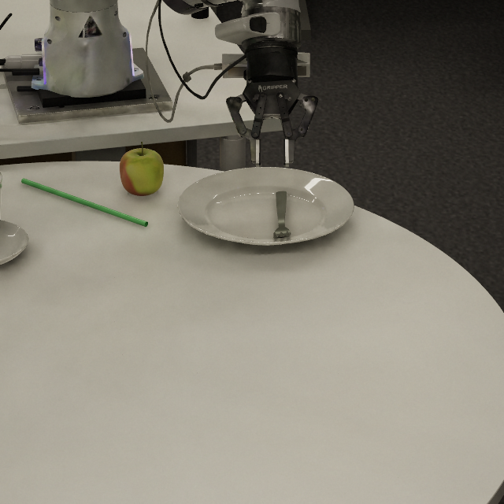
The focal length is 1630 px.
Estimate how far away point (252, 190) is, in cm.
243.4
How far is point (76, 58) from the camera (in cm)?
262.0
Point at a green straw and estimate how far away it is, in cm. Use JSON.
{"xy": [106, 211], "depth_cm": 239.1}
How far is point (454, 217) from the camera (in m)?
4.045
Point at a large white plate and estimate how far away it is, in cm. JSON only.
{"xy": [202, 203], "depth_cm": 237.8}
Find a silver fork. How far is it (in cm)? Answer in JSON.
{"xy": [281, 209], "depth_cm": 235.6}
